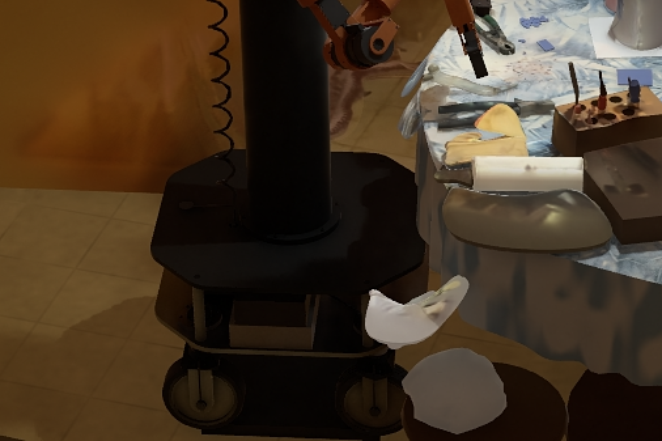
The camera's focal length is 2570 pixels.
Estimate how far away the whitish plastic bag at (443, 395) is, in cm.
433.1
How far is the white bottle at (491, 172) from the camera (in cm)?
427.7
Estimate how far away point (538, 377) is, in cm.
435.0
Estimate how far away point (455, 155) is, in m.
4.325
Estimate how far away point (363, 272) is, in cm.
469.0
